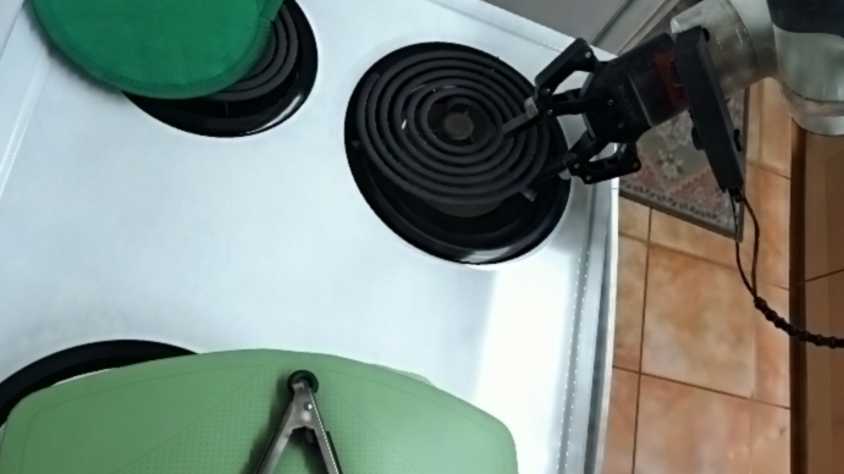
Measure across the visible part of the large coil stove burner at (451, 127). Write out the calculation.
Physical size ≈ 18.9 cm
Edges: (356, 115), (548, 140)
Size in pixels = √((548 − 356)² + (140 − 115)²) = 194 px
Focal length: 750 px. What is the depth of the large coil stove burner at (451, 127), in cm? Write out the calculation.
Distance = focal length × physical size / size in pixels = 750 × 18.9 / 194 = 73.1 cm
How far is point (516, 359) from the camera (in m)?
0.745
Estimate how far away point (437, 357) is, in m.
0.713
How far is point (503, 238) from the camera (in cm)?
78.1
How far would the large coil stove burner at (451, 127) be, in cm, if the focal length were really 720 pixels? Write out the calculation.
Distance = focal length × physical size / size in pixels = 720 × 18.9 / 194 = 70.1 cm
